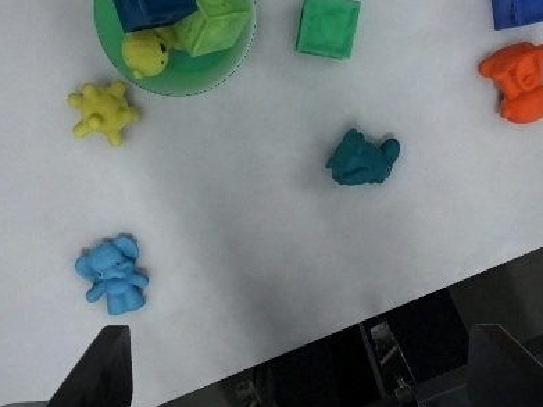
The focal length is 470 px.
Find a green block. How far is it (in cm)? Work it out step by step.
Pixel: (336, 20)
Endpoints: (299, 22), (355, 31)
Apparent size = √((355 − 299)² + (31 − 22)²) = 57 px
Actual size ≈ 5.5 cm
Depth = focal length × actual size ÷ apparent size = 470 × 5.5 ÷ 57 = 45.4 cm
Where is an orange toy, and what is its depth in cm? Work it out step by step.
Pixel: (517, 107)
Endpoints: (515, 44), (521, 123)
Apparent size = √((521 − 515)² + (123 − 44)²) = 79 px
Actual size ≈ 8.2 cm
Depth = focal length × actual size ÷ apparent size = 470 × 8.2 ÷ 79 = 48.8 cm
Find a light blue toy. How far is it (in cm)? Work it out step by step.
Pixel: (115, 263)
Endpoints: (101, 244), (126, 311)
Apparent size = √((126 − 101)² + (311 − 244)²) = 72 px
Actual size ≈ 8.7 cm
Depth = focal length × actual size ÷ apparent size = 470 × 8.7 ÷ 72 = 56.8 cm
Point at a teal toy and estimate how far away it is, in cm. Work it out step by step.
Pixel: (357, 165)
Endpoints: (334, 152), (391, 168)
Apparent size = √((391 − 334)² + (168 − 152)²) = 59 px
Actual size ≈ 6.6 cm
Depth = focal length × actual size ÷ apparent size = 470 × 6.6 ÷ 59 = 52.6 cm
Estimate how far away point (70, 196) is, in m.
0.565
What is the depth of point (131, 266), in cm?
55.6
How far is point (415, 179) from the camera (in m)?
0.549
